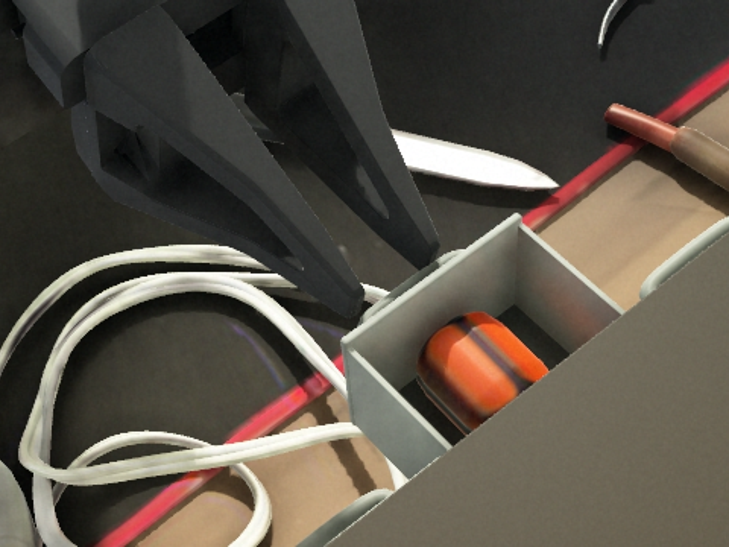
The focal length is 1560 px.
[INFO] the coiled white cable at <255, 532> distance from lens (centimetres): 47.1
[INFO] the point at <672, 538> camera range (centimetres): 30.2
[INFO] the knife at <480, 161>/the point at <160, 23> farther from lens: knife at <480, 161>
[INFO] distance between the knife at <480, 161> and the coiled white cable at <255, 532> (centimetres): 15.9
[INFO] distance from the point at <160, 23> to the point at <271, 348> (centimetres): 19.7
